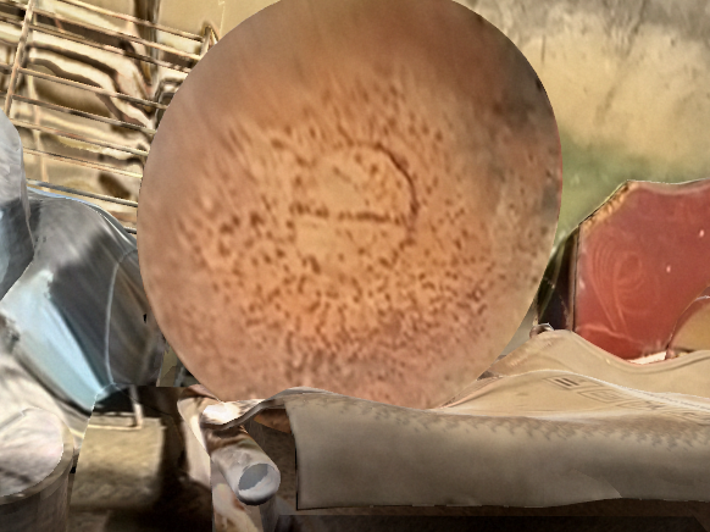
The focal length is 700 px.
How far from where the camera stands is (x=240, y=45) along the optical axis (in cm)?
50.8

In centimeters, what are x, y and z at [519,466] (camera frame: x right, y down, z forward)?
(10.0, 12.3, 43.5)

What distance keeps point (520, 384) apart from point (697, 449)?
18.8 cm

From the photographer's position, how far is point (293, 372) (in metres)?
0.600

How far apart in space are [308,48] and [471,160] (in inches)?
7.49

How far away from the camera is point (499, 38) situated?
59.0 centimetres

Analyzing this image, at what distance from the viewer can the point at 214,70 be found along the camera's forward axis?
0.503 metres

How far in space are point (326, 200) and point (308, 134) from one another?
0.197ft

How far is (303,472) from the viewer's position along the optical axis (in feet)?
1.199

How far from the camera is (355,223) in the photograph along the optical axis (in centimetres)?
62.0

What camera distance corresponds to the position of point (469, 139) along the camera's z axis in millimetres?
635

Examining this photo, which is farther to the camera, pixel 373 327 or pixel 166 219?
pixel 373 327

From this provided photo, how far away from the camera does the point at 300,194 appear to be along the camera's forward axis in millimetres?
590

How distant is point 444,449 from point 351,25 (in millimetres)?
332

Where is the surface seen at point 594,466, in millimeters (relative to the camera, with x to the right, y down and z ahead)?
(151, 126, 450)

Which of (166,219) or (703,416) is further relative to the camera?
(703,416)

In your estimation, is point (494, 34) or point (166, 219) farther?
point (494, 34)
